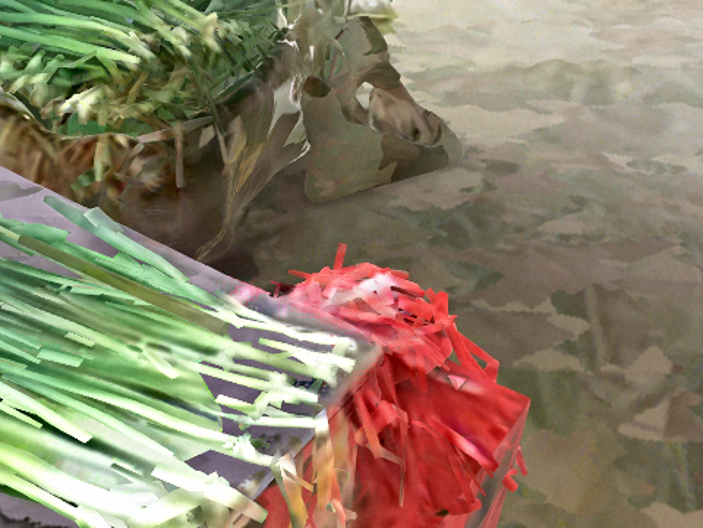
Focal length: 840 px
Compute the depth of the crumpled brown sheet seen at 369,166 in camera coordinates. 1035 millimetres
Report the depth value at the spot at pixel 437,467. 496 millimetres
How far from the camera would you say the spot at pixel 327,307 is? 502 millimetres
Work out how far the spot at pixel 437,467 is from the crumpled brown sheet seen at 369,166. 591 millimetres
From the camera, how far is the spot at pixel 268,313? 462 millimetres
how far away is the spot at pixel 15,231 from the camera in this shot 479 millimetres
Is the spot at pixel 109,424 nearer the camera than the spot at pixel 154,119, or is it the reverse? the spot at pixel 109,424
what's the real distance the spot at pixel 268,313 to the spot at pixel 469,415 155 millimetres
